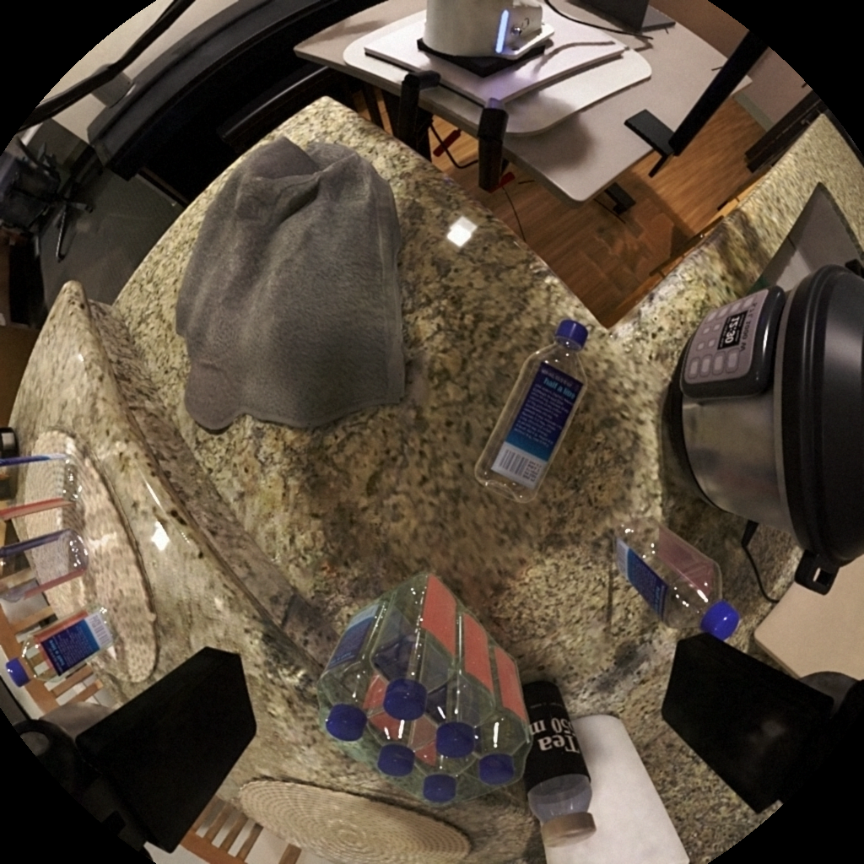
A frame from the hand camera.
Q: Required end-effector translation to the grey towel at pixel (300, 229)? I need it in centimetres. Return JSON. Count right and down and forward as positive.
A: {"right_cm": -14.5, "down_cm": -29.3, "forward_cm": 21.8}
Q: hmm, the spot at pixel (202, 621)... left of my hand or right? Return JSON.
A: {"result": "left"}
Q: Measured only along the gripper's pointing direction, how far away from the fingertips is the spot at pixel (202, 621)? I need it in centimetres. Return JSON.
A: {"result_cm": 22.2}
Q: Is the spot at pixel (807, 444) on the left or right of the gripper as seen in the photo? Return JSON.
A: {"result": "right"}
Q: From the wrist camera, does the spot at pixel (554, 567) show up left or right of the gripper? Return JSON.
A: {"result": "right"}
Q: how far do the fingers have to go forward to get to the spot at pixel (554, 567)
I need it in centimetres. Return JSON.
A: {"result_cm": 30.9}
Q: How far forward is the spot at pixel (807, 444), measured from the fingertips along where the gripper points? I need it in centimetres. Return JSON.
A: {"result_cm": 7.2}
